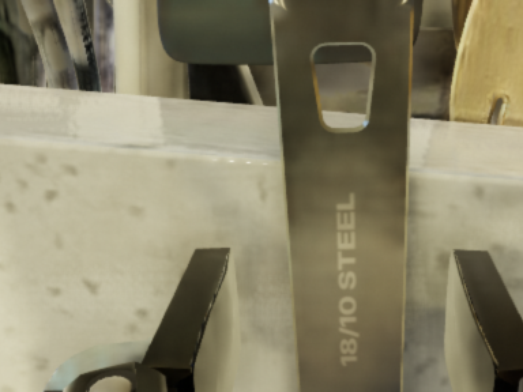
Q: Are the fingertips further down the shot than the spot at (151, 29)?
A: Yes
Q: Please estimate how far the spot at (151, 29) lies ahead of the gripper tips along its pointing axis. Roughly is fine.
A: 5 in
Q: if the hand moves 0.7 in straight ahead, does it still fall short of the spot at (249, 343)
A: No
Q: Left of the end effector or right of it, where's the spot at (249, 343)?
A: Left
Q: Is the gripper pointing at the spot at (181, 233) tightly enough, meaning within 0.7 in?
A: No
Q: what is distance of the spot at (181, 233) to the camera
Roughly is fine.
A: 5 in
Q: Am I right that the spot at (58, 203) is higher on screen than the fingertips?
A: Yes
